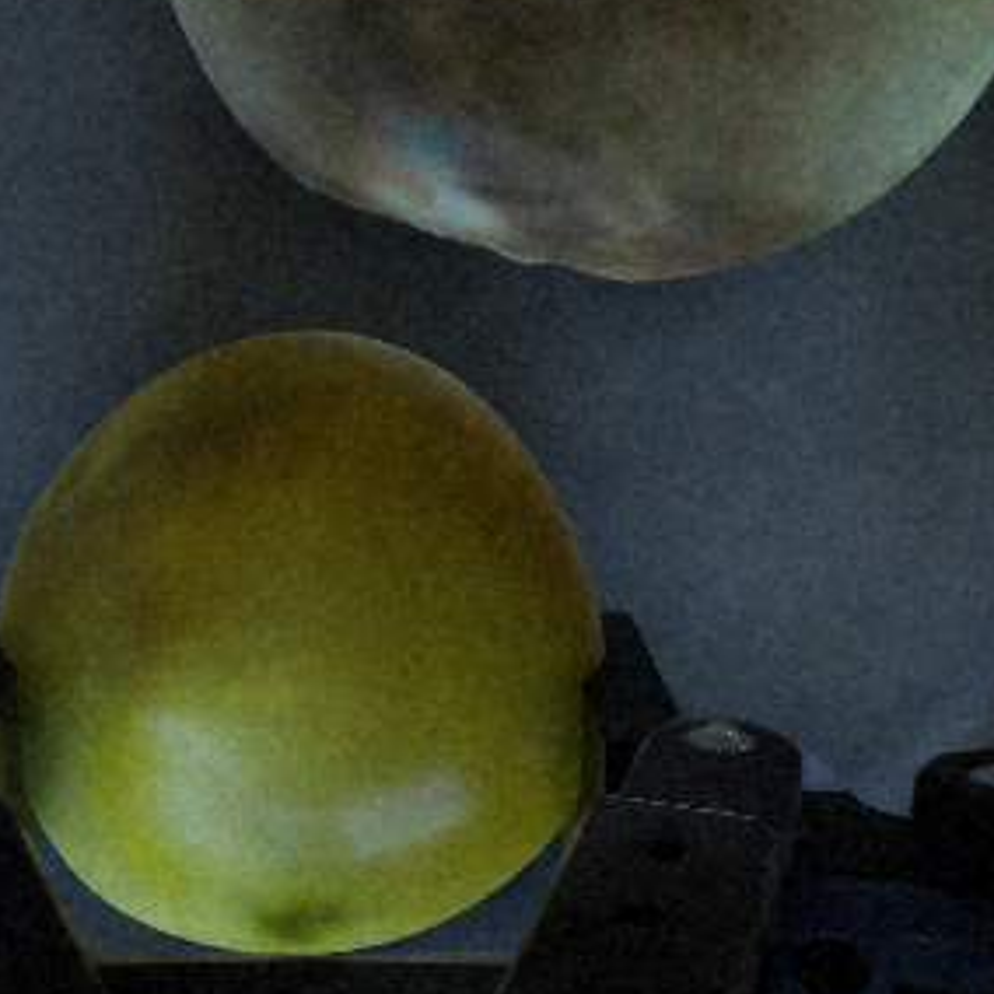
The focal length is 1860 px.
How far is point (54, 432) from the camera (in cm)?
21.8
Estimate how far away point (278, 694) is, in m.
0.155
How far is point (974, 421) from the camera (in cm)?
21.9
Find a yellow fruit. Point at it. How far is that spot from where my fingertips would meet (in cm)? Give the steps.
Where the fingertips would meet: pixel (299, 698), depth ≈ 18.9 cm
Yellow fruit: pixel (348, 719), depth ≈ 15.5 cm
Forward = object depth − fingertip depth = 15.5 − 18.9 = -3.4 cm
Right of the fingertips ≈ 0.4 cm
Down from the fingertips ≈ -0.5 cm
Total distance = √(forward² + right² + down²) = √((-3.4)² + 0.4² + (-0.5)²) = 3.5 cm
